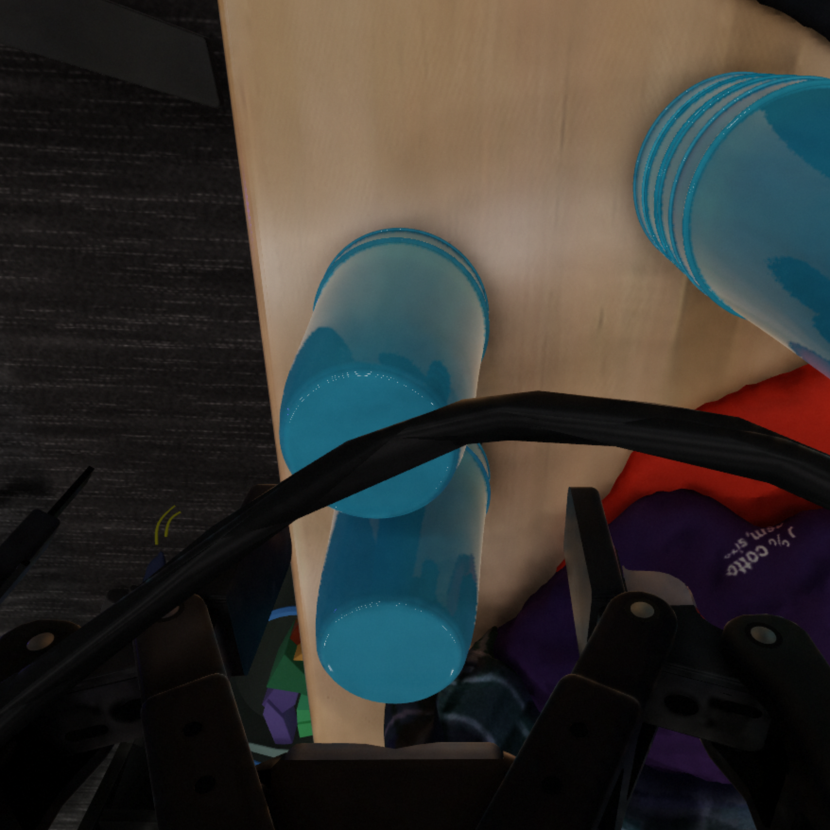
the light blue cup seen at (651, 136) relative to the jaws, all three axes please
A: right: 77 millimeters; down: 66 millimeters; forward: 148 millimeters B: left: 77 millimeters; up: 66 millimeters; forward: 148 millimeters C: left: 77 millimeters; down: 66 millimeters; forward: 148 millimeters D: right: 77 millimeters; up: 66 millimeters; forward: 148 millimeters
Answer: D: right: 77 millimeters; up: 66 millimeters; forward: 148 millimeters
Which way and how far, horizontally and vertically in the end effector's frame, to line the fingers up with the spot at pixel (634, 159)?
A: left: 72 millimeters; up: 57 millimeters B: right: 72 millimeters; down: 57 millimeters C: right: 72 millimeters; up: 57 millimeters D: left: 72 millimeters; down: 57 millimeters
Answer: C: right: 72 millimeters; up: 57 millimeters
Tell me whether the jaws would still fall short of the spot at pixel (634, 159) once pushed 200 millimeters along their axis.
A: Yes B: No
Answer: B: No
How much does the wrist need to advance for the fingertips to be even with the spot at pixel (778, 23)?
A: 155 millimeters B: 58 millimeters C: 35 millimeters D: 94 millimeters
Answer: A: 155 millimeters
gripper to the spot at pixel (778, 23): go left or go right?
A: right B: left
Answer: A: right
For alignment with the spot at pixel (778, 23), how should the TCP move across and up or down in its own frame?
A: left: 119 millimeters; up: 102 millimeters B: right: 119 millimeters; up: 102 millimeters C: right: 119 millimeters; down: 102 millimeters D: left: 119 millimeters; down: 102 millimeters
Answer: B: right: 119 millimeters; up: 102 millimeters
